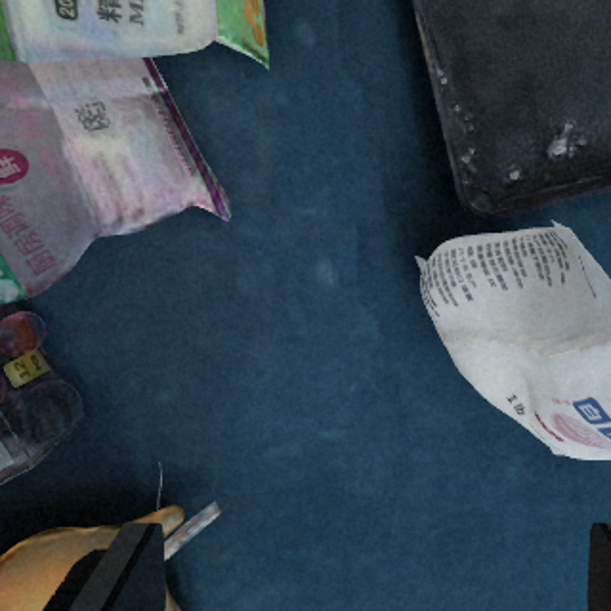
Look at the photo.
For alignment with the spot at column 182, row 589, how should the TCP move across and up or down in its own frame?
A. 11.2 cm to the right and 18.6 cm down B. 11.2 cm to the right and 18.6 cm up C. 11.2 cm to the left and 18.6 cm down D. 11.2 cm to the left and 18.6 cm up
C

How far forward, along the gripper's axis, is the spot at column 182, row 589 from the tips of the jaws?
A. 56.5 cm B. 8.1 cm C. 29.6 cm D. 15.5 cm
C

Compute the lateral displacement of the white sugar bag at column 564, row 382 from the center of the fingertips.
A. 8.4 cm to the right B. 8.4 cm to the left
A

Checking: how far is the white sugar bag at column 564, row 382 from my camera right now?
A. 32.0 cm B. 21.6 cm
A

